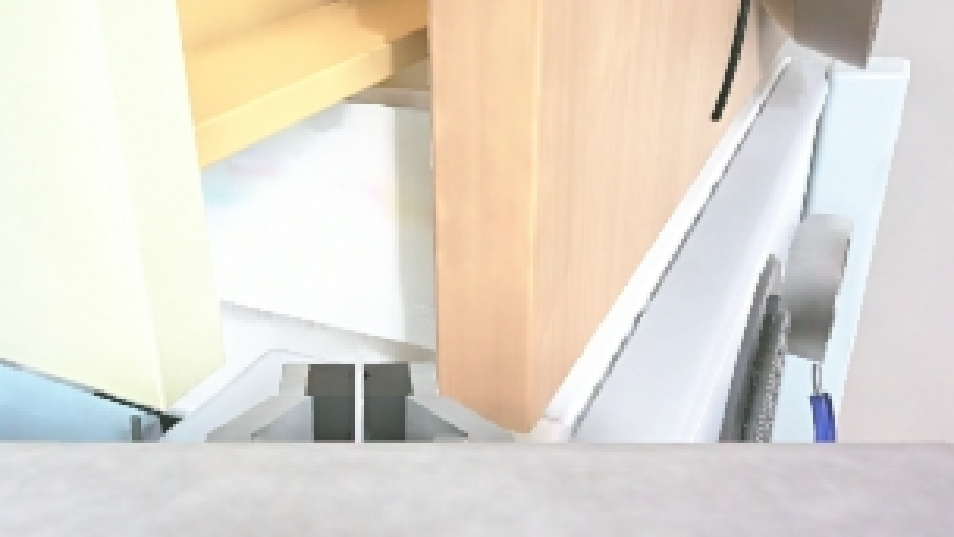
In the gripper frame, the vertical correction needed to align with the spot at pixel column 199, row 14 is 7 centimeters up.
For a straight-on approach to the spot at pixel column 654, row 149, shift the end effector 11 centimeters to the right and 2 centimeters up.
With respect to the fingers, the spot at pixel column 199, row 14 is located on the left.
